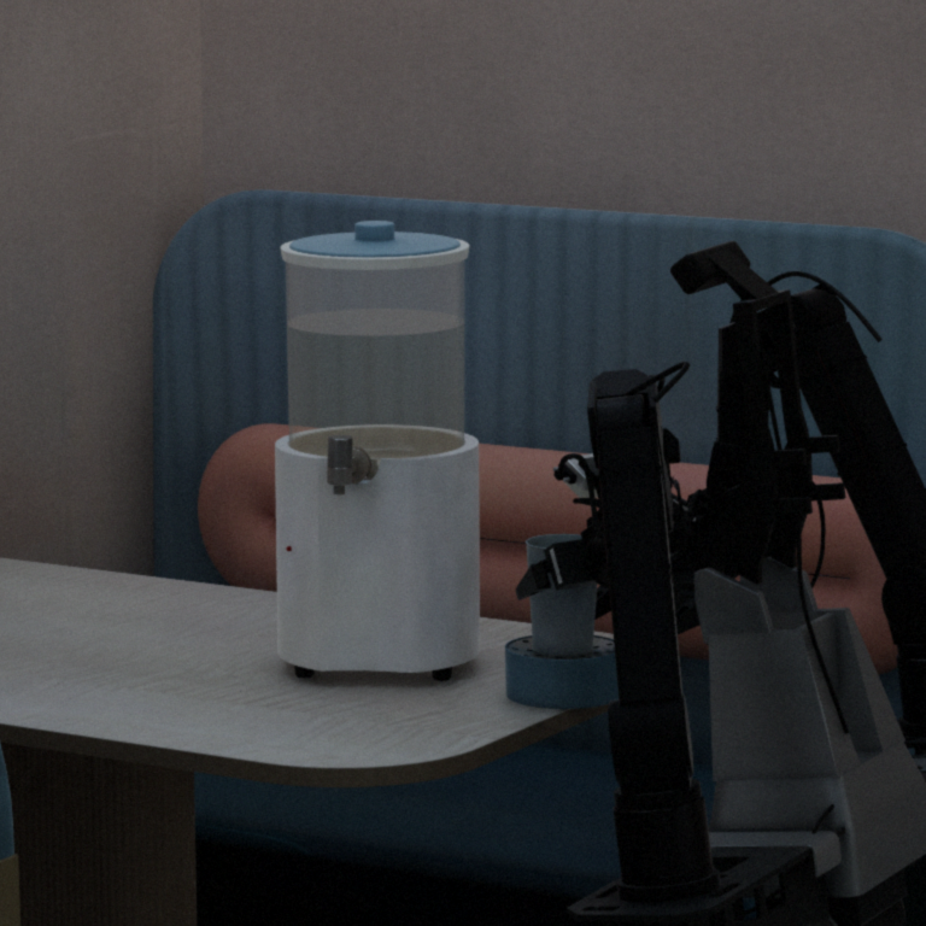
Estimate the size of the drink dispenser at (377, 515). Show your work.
Physical size ≈ 40.8 cm
Opposite edges: (374, 270), (379, 671)
Size in pixels = √((379 − 374)² + (671 − 270)²) = 401 px
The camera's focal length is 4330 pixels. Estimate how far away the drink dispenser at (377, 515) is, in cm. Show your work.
Depth = focal length × physical size ÷ size in pixels = 4330 × 40.8 ÷ 401 = 440.6 cm
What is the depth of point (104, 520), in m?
5.598
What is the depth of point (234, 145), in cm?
568.7
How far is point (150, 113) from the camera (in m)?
5.605
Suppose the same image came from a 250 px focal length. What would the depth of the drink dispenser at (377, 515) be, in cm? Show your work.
Depth = focal length × physical size ÷ size in pixels = 250 × 40.8 ÷ 401 = 25.4 cm
